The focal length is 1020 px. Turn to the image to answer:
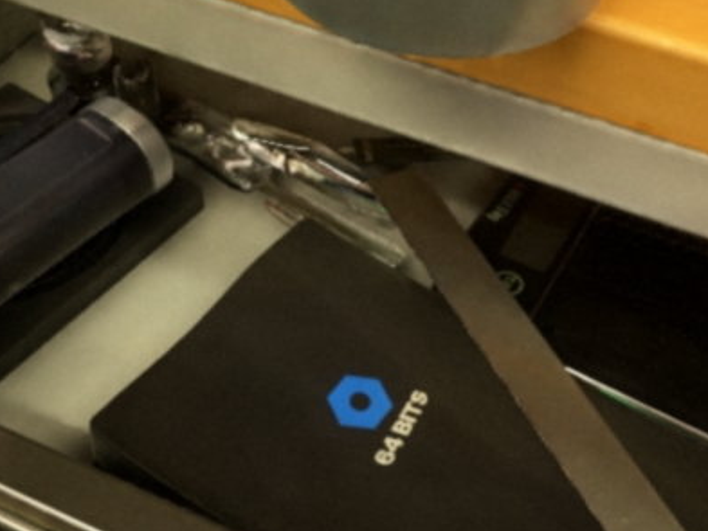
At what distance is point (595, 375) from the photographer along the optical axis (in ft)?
1.273

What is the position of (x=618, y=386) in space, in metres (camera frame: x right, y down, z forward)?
(0.100, 0.046, 0.385)

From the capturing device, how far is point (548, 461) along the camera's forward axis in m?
0.357

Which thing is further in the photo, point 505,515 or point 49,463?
point 505,515

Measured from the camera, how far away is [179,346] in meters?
0.370

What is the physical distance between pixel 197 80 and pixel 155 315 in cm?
15.7

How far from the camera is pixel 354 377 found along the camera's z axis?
14.58 inches

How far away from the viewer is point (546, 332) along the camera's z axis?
401mm

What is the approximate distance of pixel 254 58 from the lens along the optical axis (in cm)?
39.9

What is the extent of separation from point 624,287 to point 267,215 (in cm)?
16.3

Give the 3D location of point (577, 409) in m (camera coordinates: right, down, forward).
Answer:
(0.082, 0.053, 0.371)

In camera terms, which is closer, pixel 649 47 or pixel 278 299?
pixel 649 47

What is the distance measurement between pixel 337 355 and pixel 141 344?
9.2 centimetres

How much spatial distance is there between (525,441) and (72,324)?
0.193 m

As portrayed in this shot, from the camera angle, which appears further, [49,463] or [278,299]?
[278,299]

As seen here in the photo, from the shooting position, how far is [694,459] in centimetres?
36.5

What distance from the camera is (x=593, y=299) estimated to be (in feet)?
1.355
